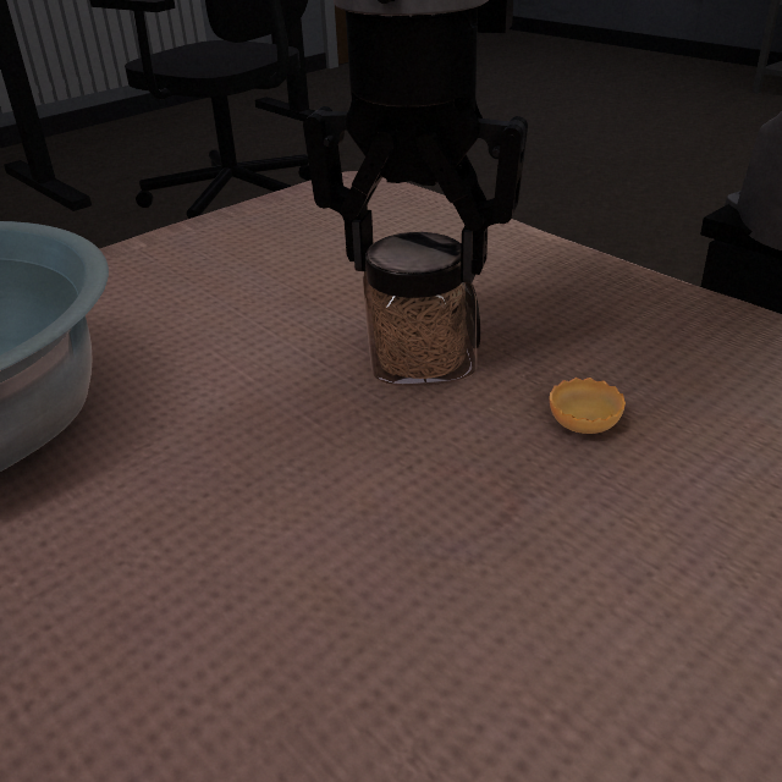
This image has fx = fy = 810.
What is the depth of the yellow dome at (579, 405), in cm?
52.9
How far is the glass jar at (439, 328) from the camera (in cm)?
55.4
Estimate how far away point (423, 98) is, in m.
0.45
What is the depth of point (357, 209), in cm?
52.8
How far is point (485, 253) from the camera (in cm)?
53.4
